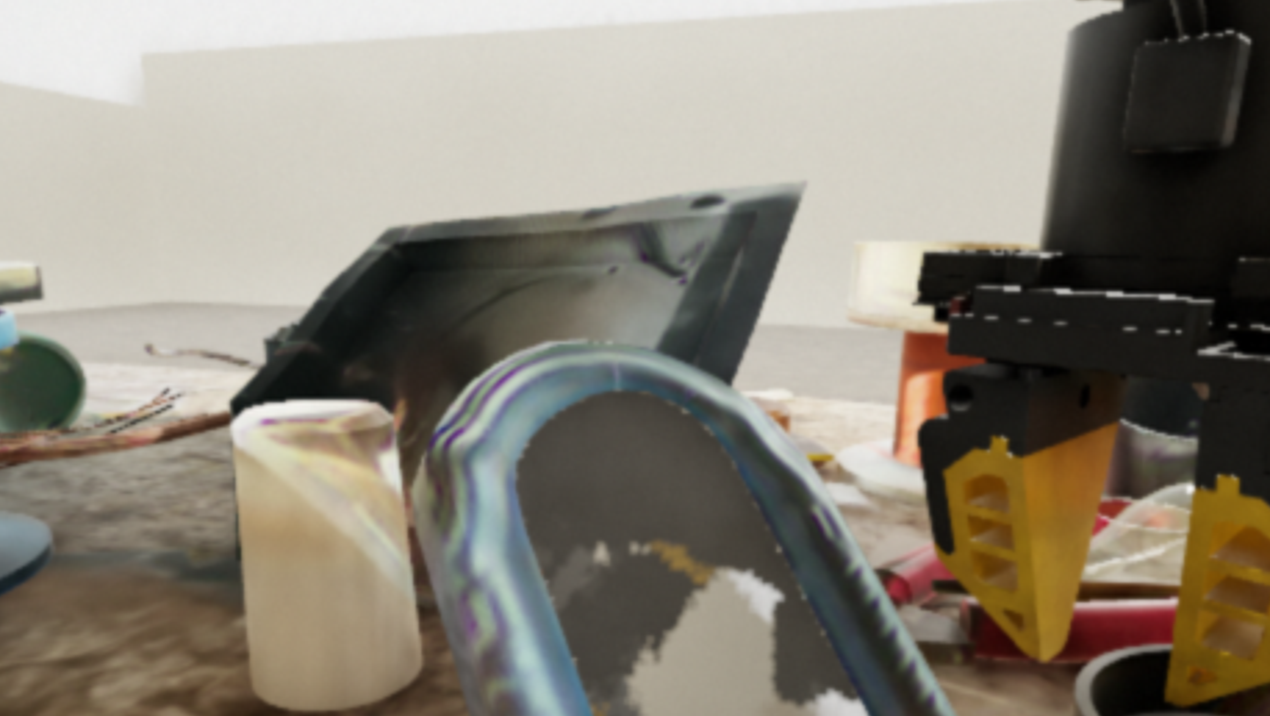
I'm curious how long the off-white cylinder is. Report lengths in cm.
=> 7.8 cm
Find the distance between the off-white cylinder and the camera. Report lengths in cm.
=> 20.3 cm
